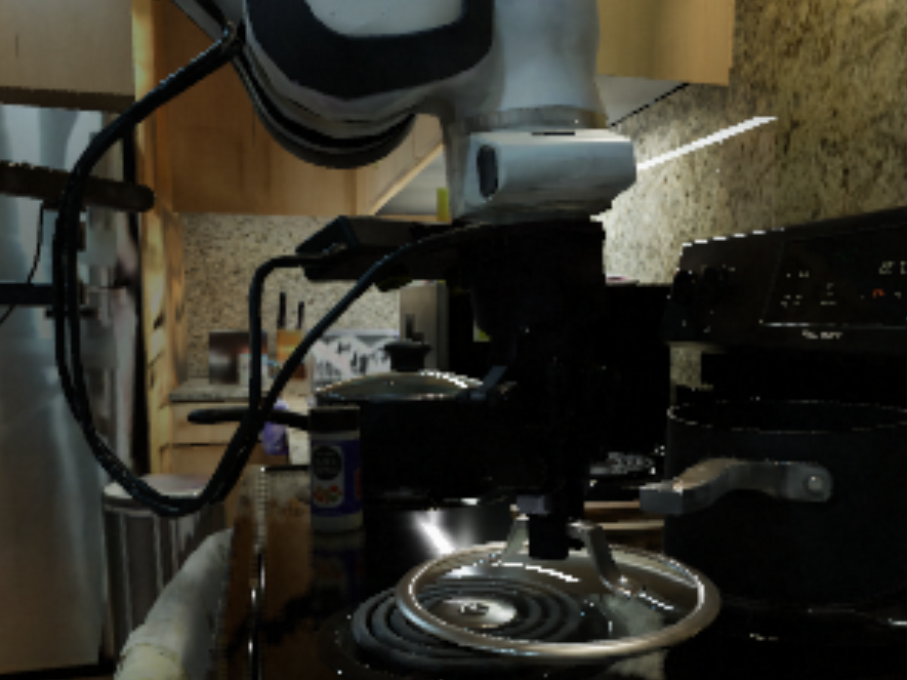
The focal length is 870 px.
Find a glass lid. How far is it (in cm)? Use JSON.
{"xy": [536, 616], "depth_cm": 42.6}
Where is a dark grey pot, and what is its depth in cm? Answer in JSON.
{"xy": [794, 484], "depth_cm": 53.0}
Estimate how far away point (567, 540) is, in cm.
46.5
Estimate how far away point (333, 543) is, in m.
0.73
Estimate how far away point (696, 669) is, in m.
0.47
